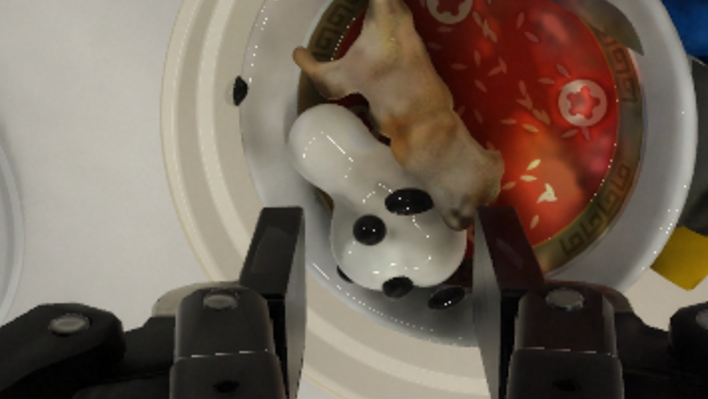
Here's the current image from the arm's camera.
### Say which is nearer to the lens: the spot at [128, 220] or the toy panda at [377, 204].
toy panda at [377, 204]

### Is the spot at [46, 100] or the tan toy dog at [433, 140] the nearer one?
tan toy dog at [433, 140]

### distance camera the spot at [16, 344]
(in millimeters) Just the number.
127

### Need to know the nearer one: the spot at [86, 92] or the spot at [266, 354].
spot at [266, 354]

